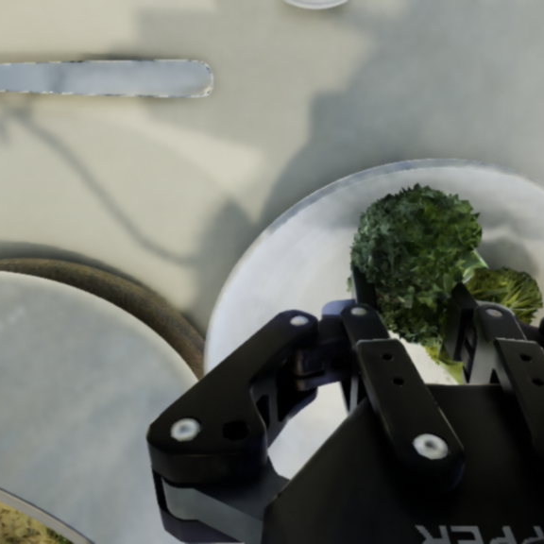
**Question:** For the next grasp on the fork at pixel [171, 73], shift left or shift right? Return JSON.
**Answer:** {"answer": "left"}

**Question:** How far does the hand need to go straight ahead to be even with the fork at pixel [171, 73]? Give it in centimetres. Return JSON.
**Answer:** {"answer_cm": 3.5}

